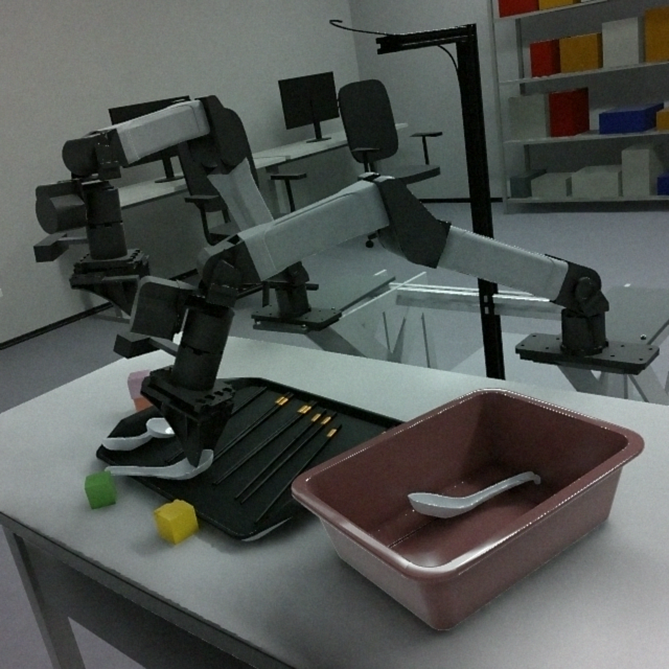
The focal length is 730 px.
The distance from the camera to the green cube near column 105, row 488 is 93 centimeters.
The distance from the camera to the white spoon near column 188, row 470 is 97 centimeters.
The distance from the camera to the yellow cube near column 175, row 521 is 82 centimeters.
The distance from the camera to the point at column 151, row 579 is 78 centimeters.
The distance from the camera to the point at column 336, row 621 is 68 centimeters.
The distance from the camera to the point at column 391, row 483 is 80 centimeters.
The point at column 361, row 439 is at a depth of 99 centimeters.
The range from the camera to the point at column 386, row 517 is 80 centimeters.
